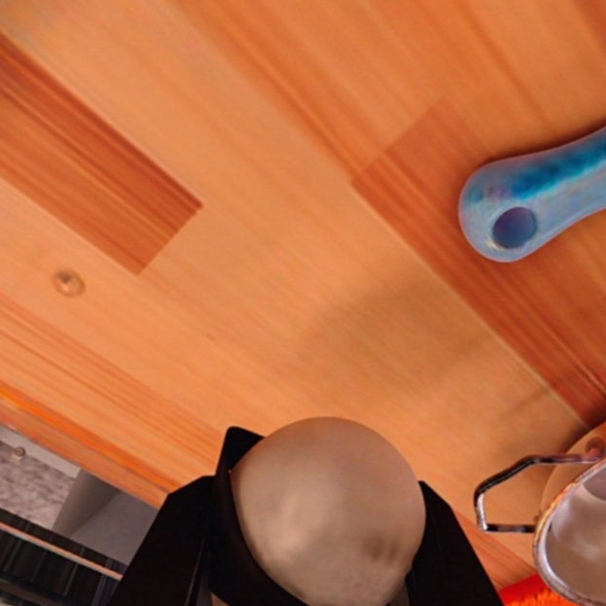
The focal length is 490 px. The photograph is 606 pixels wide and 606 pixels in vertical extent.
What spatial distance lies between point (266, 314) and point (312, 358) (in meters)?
0.02

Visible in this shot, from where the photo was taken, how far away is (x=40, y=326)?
0.15 m

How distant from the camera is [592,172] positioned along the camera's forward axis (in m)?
0.11

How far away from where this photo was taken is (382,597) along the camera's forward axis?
0.269ft

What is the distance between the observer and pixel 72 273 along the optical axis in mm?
139

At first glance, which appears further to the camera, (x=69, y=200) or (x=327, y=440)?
(x=69, y=200)

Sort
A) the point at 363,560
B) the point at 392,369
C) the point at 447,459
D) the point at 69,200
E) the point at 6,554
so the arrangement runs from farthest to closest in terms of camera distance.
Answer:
the point at 6,554, the point at 447,459, the point at 392,369, the point at 69,200, the point at 363,560

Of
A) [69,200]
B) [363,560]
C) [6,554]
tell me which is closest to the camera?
[363,560]

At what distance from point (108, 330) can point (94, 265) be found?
2.2 centimetres

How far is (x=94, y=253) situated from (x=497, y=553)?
0.653ft

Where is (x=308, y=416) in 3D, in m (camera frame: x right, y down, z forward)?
(0.002, 0.039, 0.167)

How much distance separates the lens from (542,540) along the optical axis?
156 millimetres

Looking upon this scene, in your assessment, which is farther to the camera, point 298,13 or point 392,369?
point 392,369

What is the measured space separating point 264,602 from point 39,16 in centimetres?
12.6

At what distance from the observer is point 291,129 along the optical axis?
0.12m

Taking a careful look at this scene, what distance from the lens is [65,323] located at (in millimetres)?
147

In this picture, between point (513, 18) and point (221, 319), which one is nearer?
point (513, 18)

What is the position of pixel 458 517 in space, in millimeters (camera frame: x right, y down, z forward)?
(62, 86, 196)

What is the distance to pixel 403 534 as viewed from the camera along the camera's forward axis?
0.265ft

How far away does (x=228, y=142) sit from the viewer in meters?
0.12

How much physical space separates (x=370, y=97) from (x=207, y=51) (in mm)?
39

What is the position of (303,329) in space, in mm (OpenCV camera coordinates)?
(0, 8, 149)

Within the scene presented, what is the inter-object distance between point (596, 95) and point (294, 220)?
0.08m
